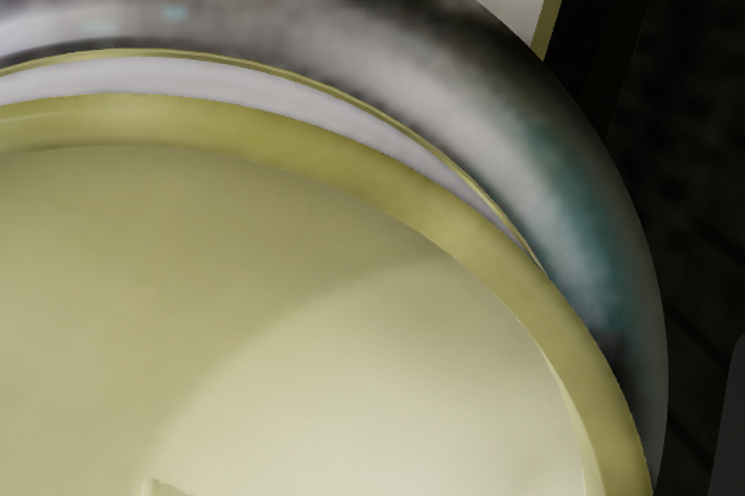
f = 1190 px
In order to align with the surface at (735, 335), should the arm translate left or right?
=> right
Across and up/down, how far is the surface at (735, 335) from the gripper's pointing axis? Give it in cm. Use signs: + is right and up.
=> [10.4, -4.1]
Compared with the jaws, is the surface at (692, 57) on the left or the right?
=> right
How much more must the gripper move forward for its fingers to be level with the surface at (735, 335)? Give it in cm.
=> 11.3
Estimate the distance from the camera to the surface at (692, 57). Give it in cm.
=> 25.9
